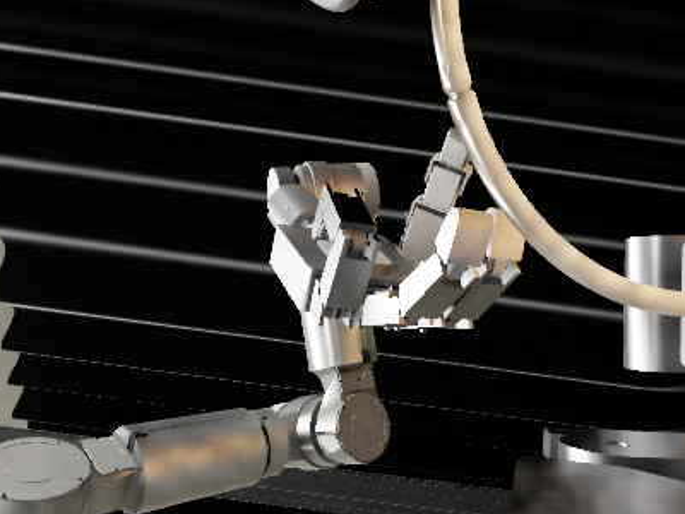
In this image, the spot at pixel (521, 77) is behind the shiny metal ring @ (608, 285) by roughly 1.25m.
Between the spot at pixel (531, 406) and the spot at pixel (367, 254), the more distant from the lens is the spot at pixel (531, 406).
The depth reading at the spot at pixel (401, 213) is 1.42m.
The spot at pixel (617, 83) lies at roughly 1.32m from the camera.
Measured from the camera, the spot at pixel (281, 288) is 1.60m away.
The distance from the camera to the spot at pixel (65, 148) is 1.45m.
